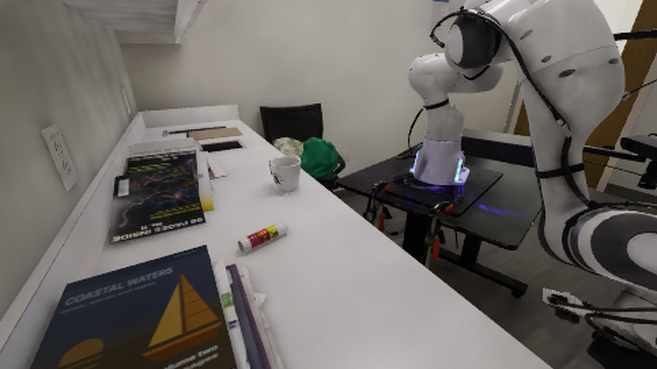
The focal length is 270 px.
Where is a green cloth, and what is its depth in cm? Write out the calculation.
Pixel: (314, 164)
Endpoints: (319, 139), (319, 177)
Size in pixels = 177 - 139 = 38 px
Actual size ≈ 23.7 cm
Depth = focal length · actual size / size in pixels = 270 · 23.7 / 38 = 168.4 cm
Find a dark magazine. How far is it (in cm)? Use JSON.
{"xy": [146, 196], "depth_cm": 73.1}
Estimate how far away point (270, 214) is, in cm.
72.6
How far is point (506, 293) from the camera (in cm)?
156.9
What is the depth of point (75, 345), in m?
0.307
